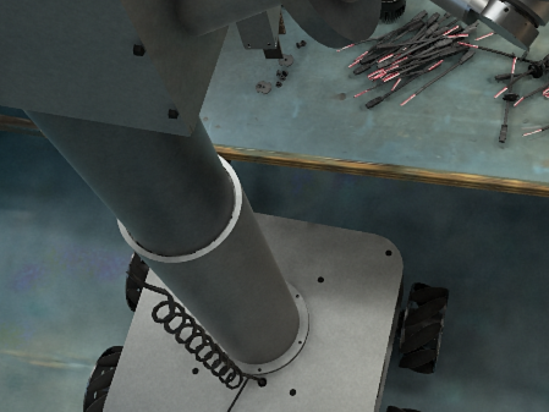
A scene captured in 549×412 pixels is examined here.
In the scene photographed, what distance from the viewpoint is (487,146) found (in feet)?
3.646

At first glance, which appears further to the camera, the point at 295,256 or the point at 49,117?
the point at 295,256

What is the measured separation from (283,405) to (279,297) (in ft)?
0.874

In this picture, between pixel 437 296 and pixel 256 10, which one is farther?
pixel 437 296

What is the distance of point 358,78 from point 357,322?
1.577 feet

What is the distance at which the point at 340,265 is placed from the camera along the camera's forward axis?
149.2 cm

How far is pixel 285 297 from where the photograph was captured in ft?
4.220

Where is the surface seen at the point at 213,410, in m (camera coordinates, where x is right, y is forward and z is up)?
(-0.110, 1.417, -0.370)

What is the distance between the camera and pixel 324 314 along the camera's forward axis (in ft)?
4.779

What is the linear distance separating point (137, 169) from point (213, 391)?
779mm

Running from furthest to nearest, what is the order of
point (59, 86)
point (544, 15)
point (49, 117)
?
point (544, 15), point (49, 117), point (59, 86)

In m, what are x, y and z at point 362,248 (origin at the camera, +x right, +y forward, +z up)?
(0.170, 1.499, -0.083)

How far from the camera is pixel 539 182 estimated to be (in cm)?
107.5

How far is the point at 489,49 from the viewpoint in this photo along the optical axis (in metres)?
1.165

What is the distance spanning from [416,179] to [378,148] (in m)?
0.072

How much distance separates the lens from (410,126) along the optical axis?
3.754ft

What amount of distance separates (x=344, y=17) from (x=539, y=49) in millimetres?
788

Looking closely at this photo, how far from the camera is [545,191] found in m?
1.073

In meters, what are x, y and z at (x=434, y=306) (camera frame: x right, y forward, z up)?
(0.319, 1.534, -0.200)

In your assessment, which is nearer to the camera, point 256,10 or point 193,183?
point 256,10

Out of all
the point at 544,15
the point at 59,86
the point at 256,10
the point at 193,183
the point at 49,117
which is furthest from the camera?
the point at 193,183

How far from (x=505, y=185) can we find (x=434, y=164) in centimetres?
10.5

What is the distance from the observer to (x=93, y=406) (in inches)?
62.06
